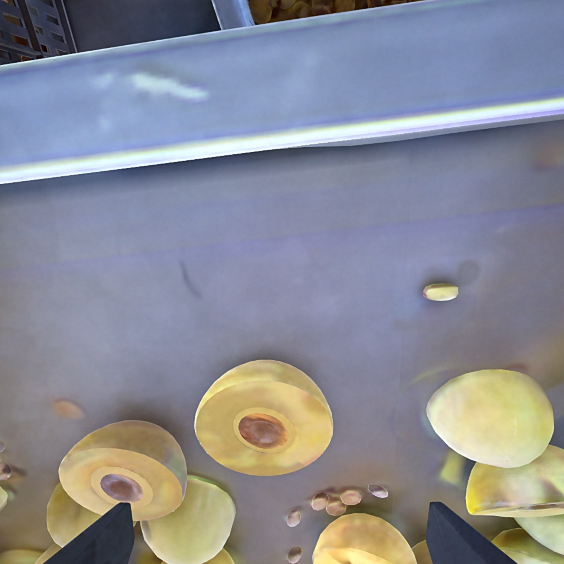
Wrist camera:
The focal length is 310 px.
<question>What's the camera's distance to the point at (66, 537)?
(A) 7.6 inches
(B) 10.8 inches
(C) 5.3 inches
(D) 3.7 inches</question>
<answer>A</answer>
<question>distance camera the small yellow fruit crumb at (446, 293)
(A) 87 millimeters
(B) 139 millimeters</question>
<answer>B</answer>
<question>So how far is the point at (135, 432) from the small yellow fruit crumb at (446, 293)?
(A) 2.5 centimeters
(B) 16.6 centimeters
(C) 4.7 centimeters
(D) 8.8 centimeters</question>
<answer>B</answer>
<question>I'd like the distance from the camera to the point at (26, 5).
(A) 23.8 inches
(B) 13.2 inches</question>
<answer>B</answer>
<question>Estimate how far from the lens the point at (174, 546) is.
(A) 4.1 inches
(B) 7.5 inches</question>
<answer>B</answer>
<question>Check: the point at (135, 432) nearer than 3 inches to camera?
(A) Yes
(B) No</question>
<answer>B</answer>
